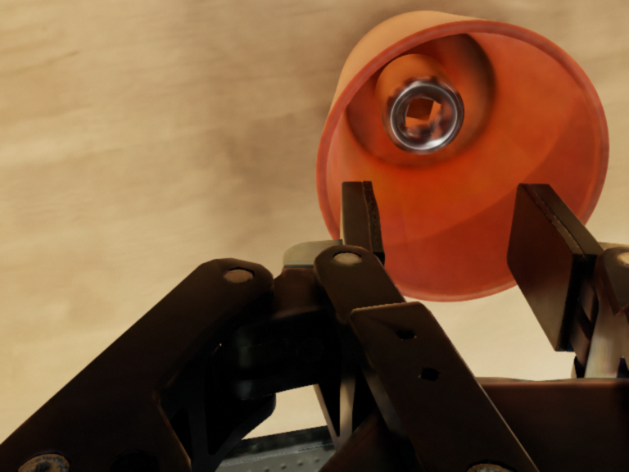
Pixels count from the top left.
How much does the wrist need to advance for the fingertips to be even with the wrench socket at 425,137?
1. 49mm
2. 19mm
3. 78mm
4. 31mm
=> 3.
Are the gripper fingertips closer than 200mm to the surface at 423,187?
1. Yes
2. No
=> 1.
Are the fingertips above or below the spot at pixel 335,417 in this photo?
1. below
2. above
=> 2.
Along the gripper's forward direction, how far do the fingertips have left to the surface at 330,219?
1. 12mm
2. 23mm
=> 2.
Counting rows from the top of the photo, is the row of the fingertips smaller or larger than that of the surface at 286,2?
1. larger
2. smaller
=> 1.
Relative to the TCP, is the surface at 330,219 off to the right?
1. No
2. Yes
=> 1.
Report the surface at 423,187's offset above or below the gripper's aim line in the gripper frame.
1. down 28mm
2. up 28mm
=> 1.
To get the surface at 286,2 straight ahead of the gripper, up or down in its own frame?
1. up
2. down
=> 1.
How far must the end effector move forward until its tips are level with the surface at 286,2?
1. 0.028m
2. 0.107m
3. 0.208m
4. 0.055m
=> 2.
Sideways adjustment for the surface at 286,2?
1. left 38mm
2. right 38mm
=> 1.
